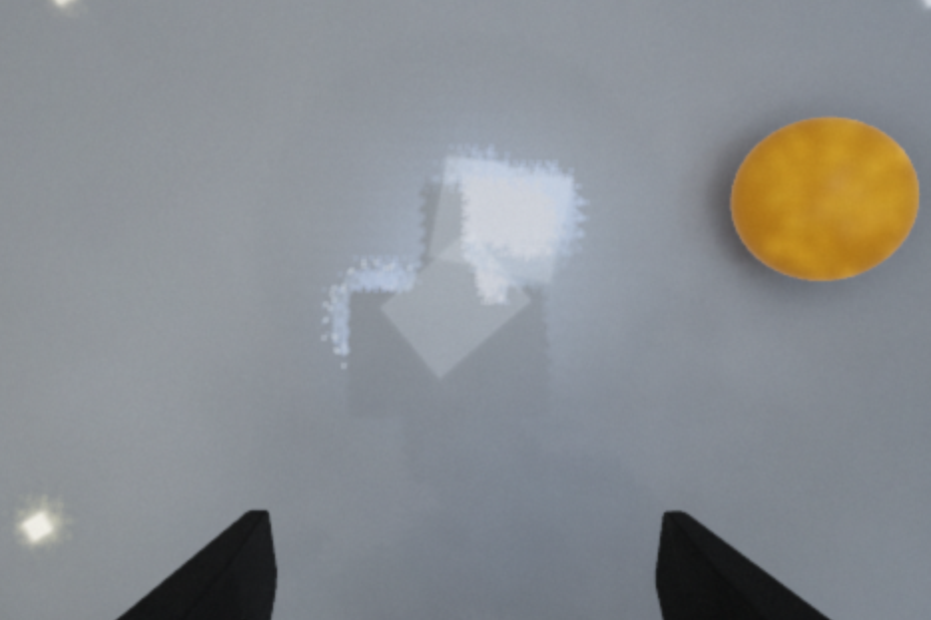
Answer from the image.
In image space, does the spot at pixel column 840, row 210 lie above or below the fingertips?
above

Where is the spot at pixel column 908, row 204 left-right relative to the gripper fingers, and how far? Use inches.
right: 4

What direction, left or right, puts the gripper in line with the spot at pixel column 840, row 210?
right

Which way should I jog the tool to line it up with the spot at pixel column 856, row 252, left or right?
right

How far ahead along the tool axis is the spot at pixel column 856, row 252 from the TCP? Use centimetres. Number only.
7

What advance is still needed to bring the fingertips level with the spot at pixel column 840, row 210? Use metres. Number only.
0.07

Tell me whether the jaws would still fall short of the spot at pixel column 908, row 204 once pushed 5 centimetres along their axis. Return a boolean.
true

